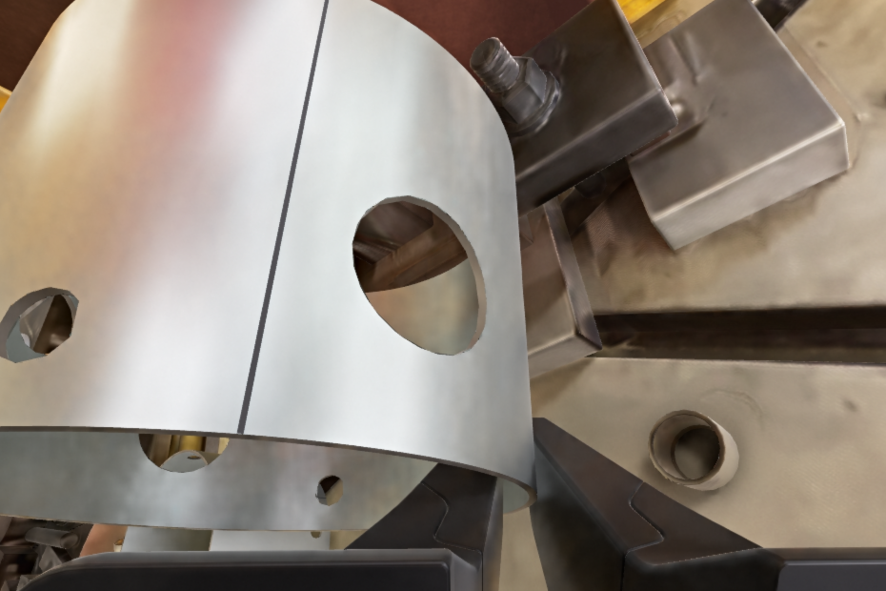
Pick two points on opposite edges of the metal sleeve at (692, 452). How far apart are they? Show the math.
Real span: about 2.5 cm
Edge pixels: (677, 483), (709, 418)
Span in the image = sqrt((709 - 677)^2 + (483 - 418)^2) = 72 px
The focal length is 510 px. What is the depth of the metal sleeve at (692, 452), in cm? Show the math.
Distance = focal length * real span / span in the image = 510 * 2.5 / 72 = 17.7 cm
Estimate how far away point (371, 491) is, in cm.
13.7
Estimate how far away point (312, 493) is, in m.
0.138
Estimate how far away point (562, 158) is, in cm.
20.4
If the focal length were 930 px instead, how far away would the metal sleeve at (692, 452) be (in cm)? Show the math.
Distance = focal length * real span / span in the image = 930 * 2.5 / 72 = 32.3 cm
